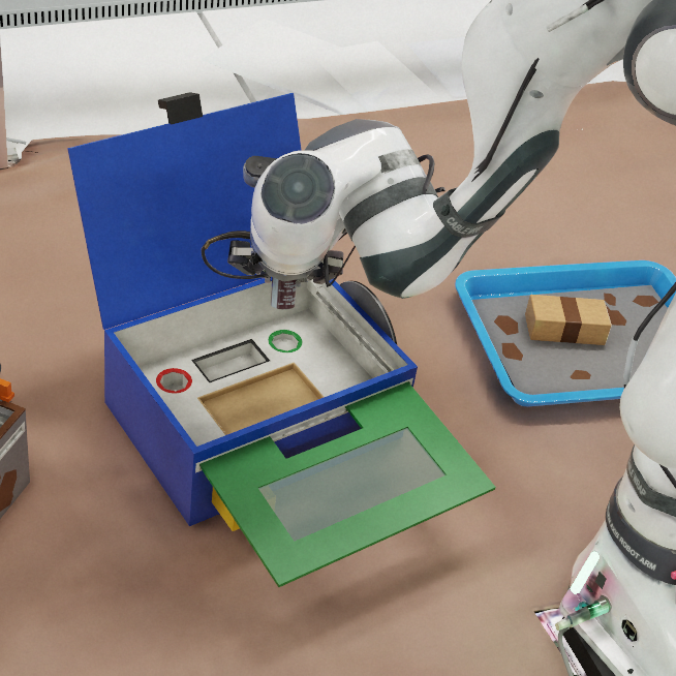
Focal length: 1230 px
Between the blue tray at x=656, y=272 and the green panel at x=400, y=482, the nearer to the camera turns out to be the green panel.
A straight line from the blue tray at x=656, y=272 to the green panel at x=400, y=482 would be 2 feet long.
